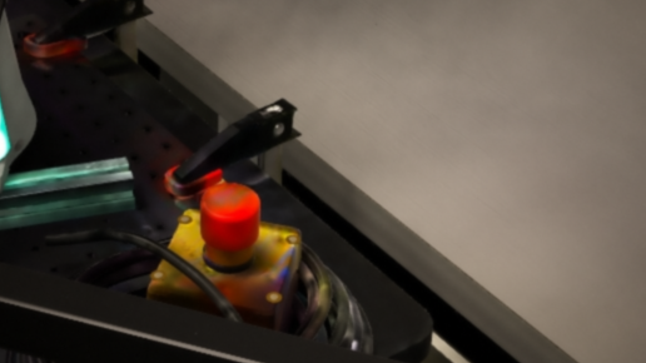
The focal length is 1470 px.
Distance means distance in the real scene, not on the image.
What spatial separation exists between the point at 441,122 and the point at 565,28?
0.199m

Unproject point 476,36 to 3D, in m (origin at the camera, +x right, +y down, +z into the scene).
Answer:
(0.133, -0.126, 1.276)

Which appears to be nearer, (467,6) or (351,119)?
(351,119)

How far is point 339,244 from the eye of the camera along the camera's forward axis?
0.966 metres

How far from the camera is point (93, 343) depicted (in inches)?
21.33

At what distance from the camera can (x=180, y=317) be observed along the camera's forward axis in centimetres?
54.2

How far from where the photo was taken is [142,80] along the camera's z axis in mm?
1119

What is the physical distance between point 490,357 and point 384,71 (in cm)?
25.3

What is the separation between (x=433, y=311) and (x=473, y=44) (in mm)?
238

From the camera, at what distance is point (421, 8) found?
4.314 ft

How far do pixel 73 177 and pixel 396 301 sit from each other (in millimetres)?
226

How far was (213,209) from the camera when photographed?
82.4 cm

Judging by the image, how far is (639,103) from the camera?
1197 millimetres

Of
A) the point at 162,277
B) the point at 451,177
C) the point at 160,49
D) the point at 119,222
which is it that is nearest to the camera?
the point at 162,277

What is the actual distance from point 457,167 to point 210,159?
21.7 cm

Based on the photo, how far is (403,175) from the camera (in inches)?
43.34

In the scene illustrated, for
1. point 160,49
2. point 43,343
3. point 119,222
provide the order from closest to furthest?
point 43,343, point 119,222, point 160,49

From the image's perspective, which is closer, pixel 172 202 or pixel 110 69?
pixel 172 202

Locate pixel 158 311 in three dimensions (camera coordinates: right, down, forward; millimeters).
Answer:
(-61, 48, 544)

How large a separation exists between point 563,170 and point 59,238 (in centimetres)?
40.7

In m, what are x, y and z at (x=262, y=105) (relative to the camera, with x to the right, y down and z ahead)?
(-0.048, -0.060, 1.173)

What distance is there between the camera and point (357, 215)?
1099mm
